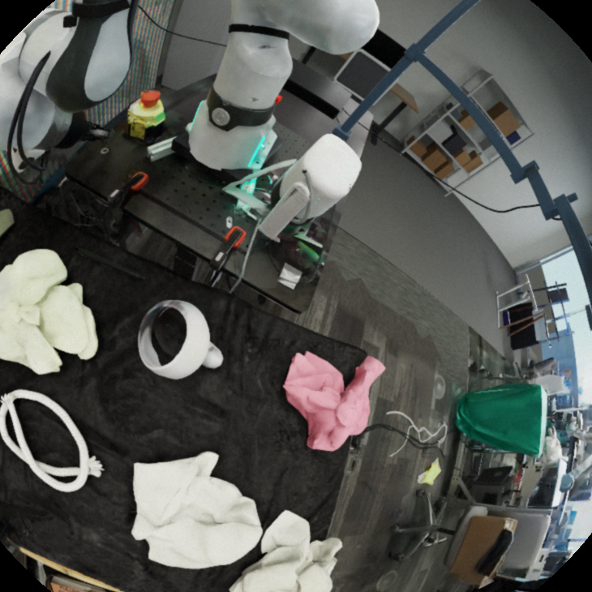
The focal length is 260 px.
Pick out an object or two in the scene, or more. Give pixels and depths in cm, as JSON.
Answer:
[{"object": "pink shirt", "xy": [339, 407], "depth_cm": 36.6}, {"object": "controller", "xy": [196, 349], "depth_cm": 25.7}, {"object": "green towel", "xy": [57, 317], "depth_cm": 26.0}, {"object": "emergency stop button", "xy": [144, 122], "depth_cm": 38.4}, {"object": "white towel", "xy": [182, 505], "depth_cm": 25.6}]

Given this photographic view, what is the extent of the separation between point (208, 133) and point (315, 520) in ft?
2.381

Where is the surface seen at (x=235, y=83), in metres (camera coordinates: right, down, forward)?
(-0.088, -0.313, 0.291)

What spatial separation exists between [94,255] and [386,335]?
185.1 centimetres

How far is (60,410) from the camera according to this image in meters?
0.235

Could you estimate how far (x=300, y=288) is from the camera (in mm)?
515

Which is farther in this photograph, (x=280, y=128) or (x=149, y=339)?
(x=280, y=128)

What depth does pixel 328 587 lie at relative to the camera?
24.0 centimetres

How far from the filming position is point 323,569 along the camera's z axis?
0.859ft

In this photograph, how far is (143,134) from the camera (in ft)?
1.341

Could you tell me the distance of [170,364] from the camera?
24.5cm

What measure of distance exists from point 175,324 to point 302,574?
0.447 m

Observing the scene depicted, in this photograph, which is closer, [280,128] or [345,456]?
[345,456]

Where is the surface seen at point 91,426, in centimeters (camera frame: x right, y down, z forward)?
(-29.2, 18.6, 26.1)

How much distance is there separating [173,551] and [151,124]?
76.5cm

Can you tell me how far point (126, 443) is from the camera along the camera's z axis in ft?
0.927

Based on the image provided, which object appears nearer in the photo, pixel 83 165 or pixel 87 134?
pixel 87 134

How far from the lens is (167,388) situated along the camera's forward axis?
34.2 centimetres
